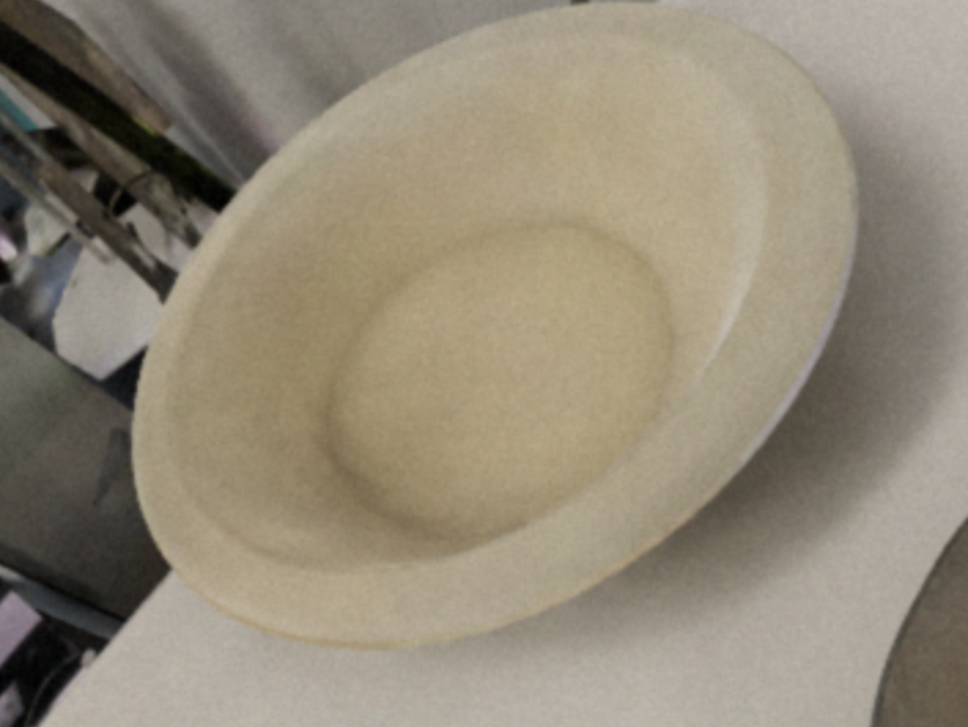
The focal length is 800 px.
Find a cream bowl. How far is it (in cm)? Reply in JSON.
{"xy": [645, 196], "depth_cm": 18.5}
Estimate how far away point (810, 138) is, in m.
0.134
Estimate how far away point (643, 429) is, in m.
0.166
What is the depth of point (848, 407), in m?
0.148
